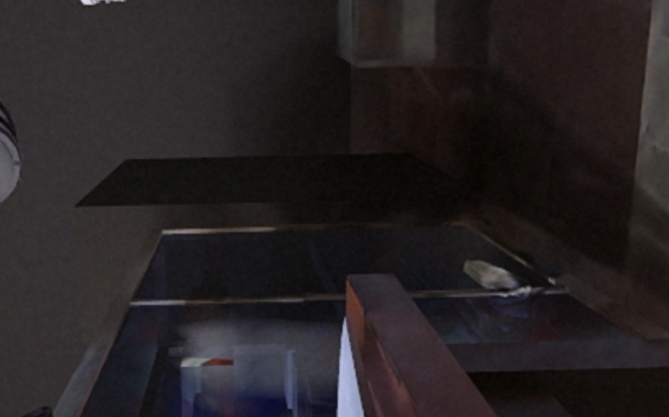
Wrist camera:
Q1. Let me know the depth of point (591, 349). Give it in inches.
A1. 16 in.

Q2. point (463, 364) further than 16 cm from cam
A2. Yes.

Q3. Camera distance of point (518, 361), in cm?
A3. 39 cm.

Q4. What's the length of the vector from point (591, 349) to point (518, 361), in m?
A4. 0.04 m.

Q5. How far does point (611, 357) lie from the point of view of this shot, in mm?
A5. 402 mm.

